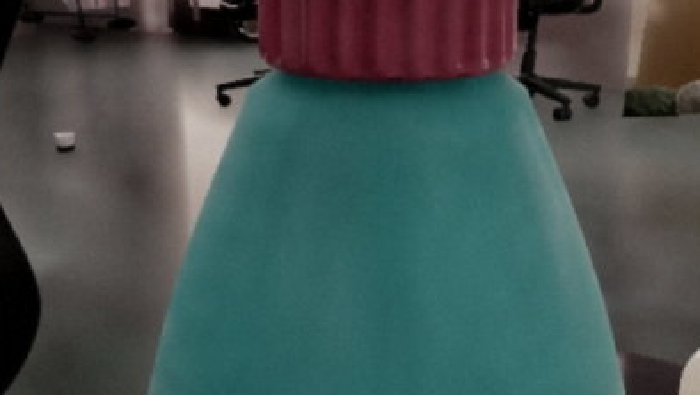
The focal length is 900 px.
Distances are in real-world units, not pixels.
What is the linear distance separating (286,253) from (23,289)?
0.952m

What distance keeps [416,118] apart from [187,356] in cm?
3.9

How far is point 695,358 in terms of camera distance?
387mm

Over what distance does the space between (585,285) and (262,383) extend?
4.1 cm

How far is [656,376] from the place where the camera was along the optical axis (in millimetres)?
560

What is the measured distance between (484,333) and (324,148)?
2.7 centimetres

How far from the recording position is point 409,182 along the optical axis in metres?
0.097

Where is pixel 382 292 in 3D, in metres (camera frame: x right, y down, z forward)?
(0.004, 0.010, 0.096)

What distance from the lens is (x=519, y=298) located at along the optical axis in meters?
0.100

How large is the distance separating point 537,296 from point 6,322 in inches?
36.22

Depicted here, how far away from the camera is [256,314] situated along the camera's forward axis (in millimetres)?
101

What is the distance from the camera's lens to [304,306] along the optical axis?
98 millimetres

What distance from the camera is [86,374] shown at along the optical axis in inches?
68.38

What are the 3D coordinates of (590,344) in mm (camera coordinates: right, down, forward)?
(29, 18, 108)

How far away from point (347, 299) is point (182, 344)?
24 millimetres

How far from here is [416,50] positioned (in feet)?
0.319

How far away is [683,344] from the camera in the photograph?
1760 mm

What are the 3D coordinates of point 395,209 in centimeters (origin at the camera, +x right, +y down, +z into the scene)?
(0.5, 0.1, 9.7)
